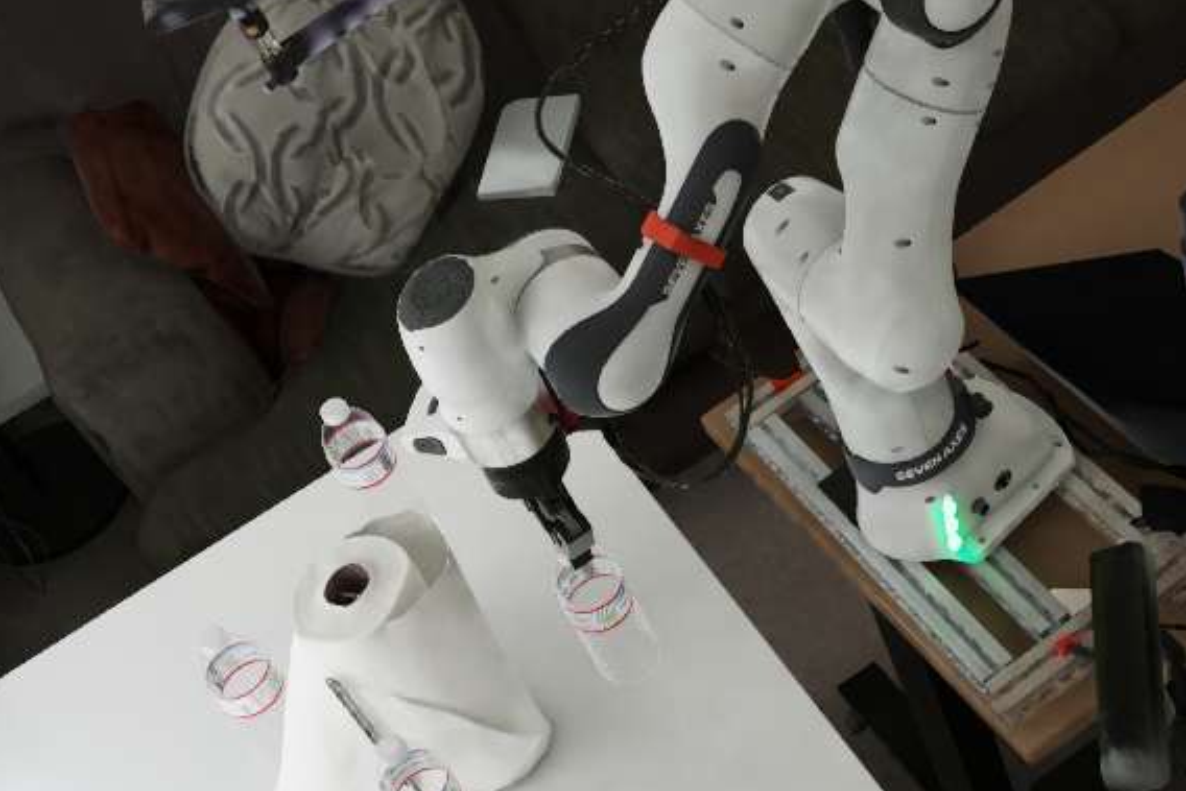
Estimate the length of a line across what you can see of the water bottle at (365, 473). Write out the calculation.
True size: about 6.2 cm
Edges: (344, 486), (396, 455)
Size in pixels = sqrt((396 - 344)^2 + (486 - 455)^2) = 61 px
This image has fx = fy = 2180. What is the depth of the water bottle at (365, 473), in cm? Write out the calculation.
Depth = focal length * true size / size in pixels = 2180 * 6.2 / 61 = 221.6 cm
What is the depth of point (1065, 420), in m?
2.19
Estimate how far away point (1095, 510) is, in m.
2.12
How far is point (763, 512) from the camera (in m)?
3.19
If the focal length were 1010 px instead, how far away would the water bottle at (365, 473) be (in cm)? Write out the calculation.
Depth = focal length * true size / size in pixels = 1010 * 6.2 / 61 = 102.7 cm
